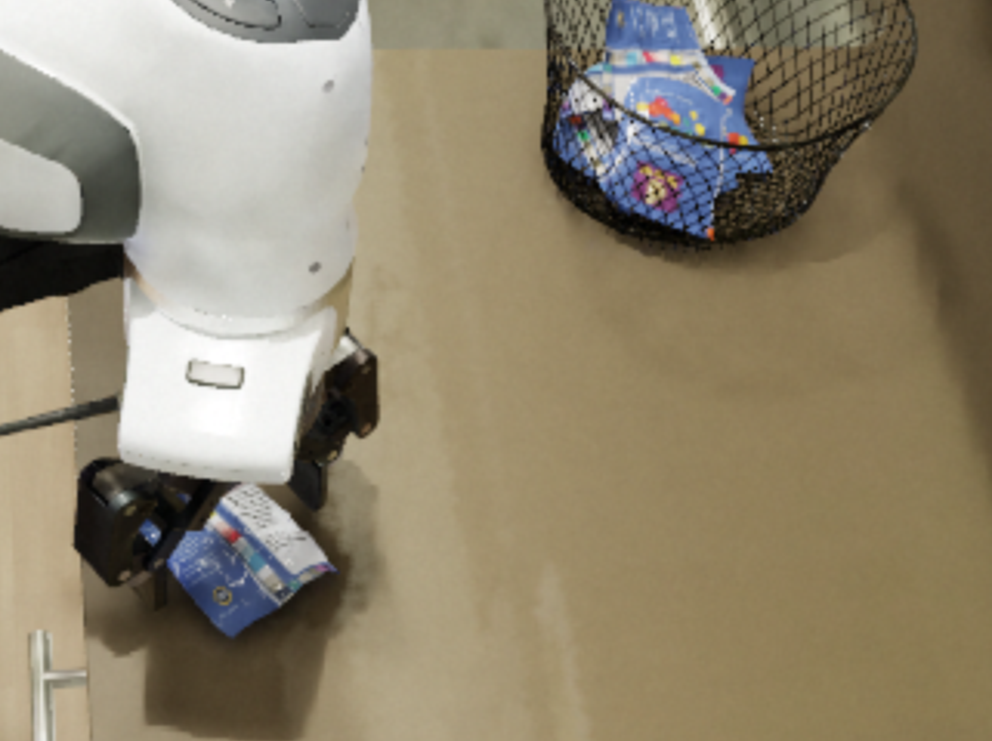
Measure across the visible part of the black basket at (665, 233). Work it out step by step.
Physical span ≈ 18.6 cm
Edges: (547, 75), (904, 82)
Apparent span = √((904 - 547)² + (82 - 75)²) = 357 px
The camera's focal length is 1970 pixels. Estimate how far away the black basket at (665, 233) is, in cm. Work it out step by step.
Distance from the camera = focal length · physical span / apparent span = 1970 · 18.6 / 357 = 102.6 cm
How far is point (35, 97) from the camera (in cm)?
64.5
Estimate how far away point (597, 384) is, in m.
1.007
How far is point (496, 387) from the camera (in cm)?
99.8
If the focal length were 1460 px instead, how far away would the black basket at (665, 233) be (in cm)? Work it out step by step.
Distance from the camera = focal length · physical span / apparent span = 1460 · 18.6 / 357 = 76.1 cm
